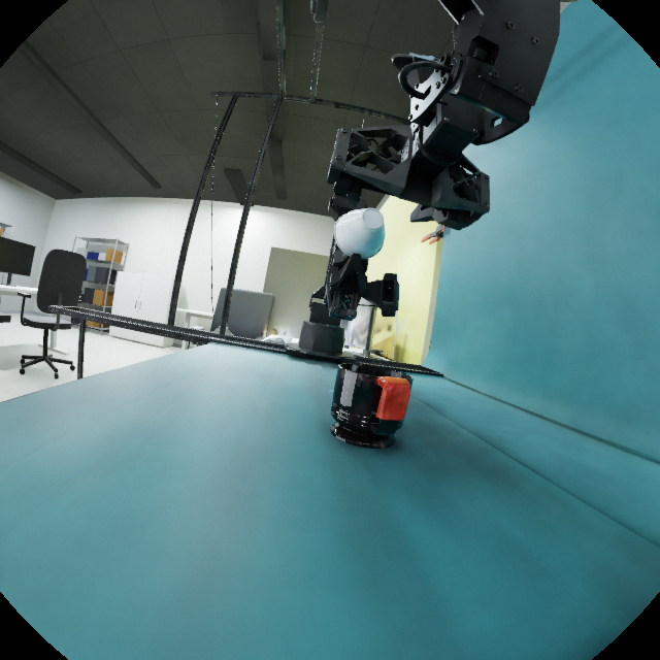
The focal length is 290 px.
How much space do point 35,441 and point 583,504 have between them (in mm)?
385

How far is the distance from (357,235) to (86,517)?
1.314 feet

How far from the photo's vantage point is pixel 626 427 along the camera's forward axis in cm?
24.2

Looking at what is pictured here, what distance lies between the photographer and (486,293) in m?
0.706

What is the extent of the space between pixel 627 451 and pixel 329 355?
2.217ft

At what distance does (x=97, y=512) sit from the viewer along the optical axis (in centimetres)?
8.4

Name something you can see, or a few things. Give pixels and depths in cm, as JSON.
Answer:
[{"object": "white cup", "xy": [361, 235], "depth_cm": 37.9}, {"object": "black container", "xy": [372, 410], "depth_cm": 23.7}]

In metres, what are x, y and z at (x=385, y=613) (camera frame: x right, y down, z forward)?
(0.021, 0.106, 0.070)

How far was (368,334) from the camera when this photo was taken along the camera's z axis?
1.295 m

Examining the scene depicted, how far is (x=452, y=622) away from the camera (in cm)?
6.2

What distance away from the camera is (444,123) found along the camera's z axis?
14.0 cm

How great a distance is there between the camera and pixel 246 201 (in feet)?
3.015

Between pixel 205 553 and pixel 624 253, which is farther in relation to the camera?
pixel 624 253

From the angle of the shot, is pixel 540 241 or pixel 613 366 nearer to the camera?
pixel 613 366

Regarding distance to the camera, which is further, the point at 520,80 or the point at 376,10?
the point at 376,10

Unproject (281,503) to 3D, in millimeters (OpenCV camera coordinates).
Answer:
(-27, 97, 140)

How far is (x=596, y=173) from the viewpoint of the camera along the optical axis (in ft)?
1.052

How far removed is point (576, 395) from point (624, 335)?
0.133m
